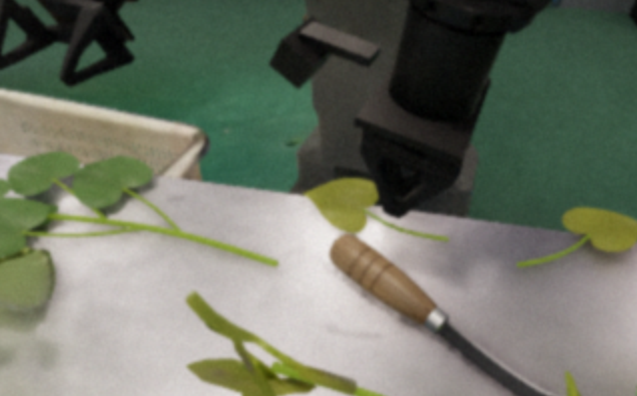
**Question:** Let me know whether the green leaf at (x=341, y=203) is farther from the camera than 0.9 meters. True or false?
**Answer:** false

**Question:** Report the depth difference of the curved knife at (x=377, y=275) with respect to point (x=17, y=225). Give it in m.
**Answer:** approx. -0.079 meters

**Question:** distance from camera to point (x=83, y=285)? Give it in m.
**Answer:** approx. 0.329 meters

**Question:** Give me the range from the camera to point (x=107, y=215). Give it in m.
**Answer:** approx. 0.386 meters

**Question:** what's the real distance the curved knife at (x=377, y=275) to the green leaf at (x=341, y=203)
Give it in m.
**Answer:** approx. 0.096 meters

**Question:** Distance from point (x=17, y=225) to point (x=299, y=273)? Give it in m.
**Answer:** approx. 0.223 meters

